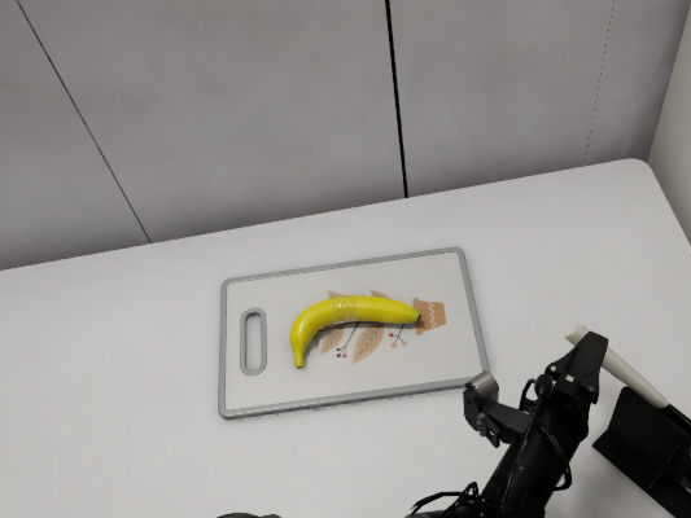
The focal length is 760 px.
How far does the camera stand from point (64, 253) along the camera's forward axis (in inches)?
49.45

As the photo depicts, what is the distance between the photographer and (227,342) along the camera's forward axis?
108.3cm

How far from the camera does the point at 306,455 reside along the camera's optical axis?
978 millimetres

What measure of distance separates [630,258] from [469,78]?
351 millimetres

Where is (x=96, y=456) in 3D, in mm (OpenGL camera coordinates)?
(-330, -262, -1016)

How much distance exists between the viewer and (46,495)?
993 mm

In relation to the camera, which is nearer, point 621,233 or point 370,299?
point 370,299

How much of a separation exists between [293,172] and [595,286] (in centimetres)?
48.2

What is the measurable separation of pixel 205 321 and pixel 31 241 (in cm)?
33.3

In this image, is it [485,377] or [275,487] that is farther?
[275,487]

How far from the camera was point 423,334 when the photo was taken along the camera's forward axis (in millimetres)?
1049

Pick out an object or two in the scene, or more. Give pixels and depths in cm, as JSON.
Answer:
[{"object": "yellow banana", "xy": [386, 312], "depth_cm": 104.1}, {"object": "knife", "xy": [633, 377], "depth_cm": 82.8}]

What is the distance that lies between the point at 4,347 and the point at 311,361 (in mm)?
469

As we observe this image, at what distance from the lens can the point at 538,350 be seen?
1023 mm

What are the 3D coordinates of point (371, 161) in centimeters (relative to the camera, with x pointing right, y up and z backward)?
(4.0, 15.2, -117.3)

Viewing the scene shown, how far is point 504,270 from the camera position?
3.633 ft

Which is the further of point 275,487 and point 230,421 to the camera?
point 230,421

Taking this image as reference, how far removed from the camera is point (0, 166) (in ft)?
3.58
